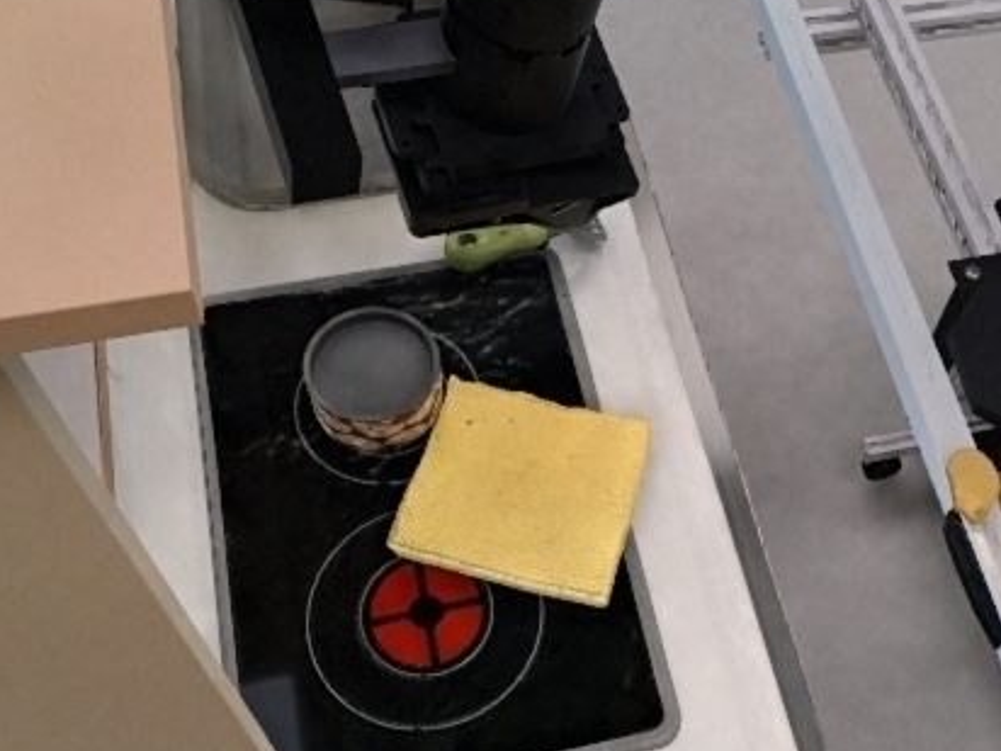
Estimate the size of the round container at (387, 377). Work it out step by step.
Actual size ≈ 7.1 cm
Opposite edges: (372, 306), (372, 452)
Size in pixels = 452 - 306 = 146 px
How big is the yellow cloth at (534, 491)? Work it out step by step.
Actual size ≈ 10.5 cm
Opposite edges: (420, 463), (631, 516)
Size in pixels = √((631 - 420)² + (516 - 463)²) = 218 px
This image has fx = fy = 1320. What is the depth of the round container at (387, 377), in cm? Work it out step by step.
Depth = focal length · actual size / size in pixels = 1320 · 7.1 / 146 = 64.2 cm
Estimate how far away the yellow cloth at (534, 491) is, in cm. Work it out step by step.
Depth = focal length · actual size / size in pixels = 1320 · 10.5 / 218 = 63.6 cm
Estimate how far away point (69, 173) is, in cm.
18.9
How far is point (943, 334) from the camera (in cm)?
136.9
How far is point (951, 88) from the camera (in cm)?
175.0
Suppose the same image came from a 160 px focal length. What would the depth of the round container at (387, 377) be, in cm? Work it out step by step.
Depth = focal length · actual size / size in pixels = 160 · 7.1 / 146 = 7.8 cm
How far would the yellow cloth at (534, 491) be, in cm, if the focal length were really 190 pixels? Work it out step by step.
Depth = focal length · actual size / size in pixels = 190 · 10.5 / 218 = 9.2 cm
